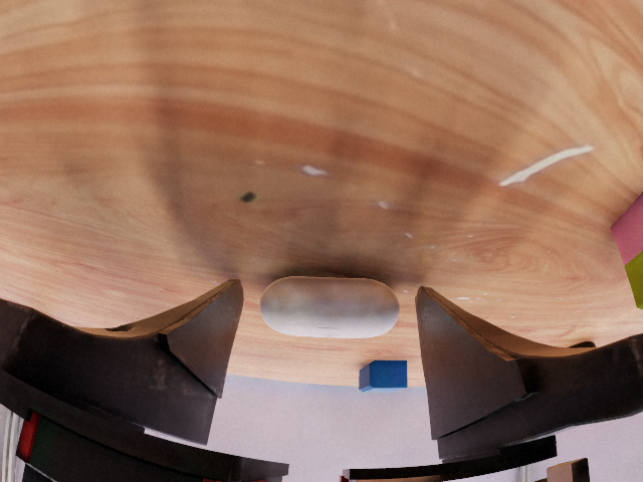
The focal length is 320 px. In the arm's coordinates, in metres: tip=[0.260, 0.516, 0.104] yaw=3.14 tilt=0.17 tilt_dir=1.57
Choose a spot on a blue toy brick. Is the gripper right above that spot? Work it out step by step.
Blue toy brick: at (371, 381)
Going straight down, the gripper lands at: (330, 271)
Offset right in the picture ≈ 0.045 m
Offset up in the picture ≈ -0.222 m
Picture right, in the arm's axes = (cos(yaw), sin(yaw)) = (cos(3.14), sin(3.14)) = (-1.000, 0.002)
Picture up, in the arm's axes = (-sin(yaw), cos(yaw)) = (-0.002, -1.000)
Move = offset right × picture right + offset up × picture up = 0.045 × (-1.000, 0.002) + (-0.222) × (-0.002, -1.000) = (-0.045, 0.222) m
Target = tip + move = (0.260, 0.516) + (-0.045, 0.222) = (0.215, 0.738) m
Distance to move = √((-0.045)² + 0.222²) = 0.227 m
Lined up (within 0.02 m)? 0.227 ≥ 0.02, so no
